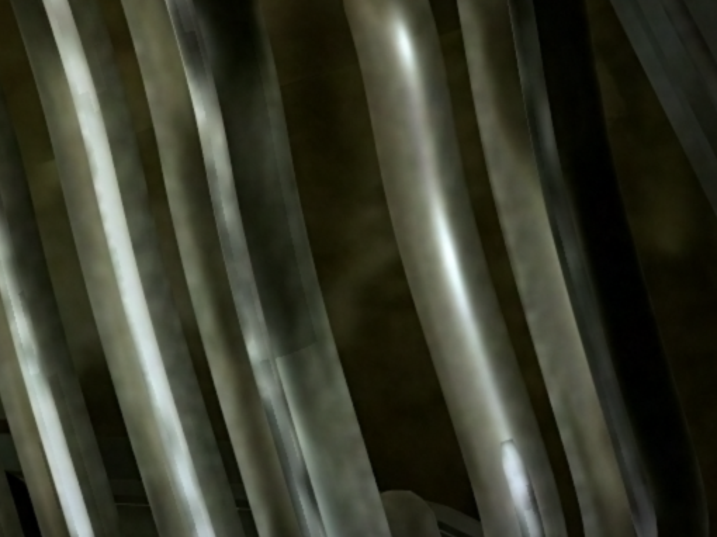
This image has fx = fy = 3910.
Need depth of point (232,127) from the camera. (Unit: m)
~0.503 metres.

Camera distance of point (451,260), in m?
~0.556 metres.

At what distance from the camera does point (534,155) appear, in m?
~0.530 metres.

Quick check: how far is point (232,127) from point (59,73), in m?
~0.035 metres.

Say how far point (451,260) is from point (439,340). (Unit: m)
~0.012 metres.

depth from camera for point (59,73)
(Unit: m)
~0.527 metres.

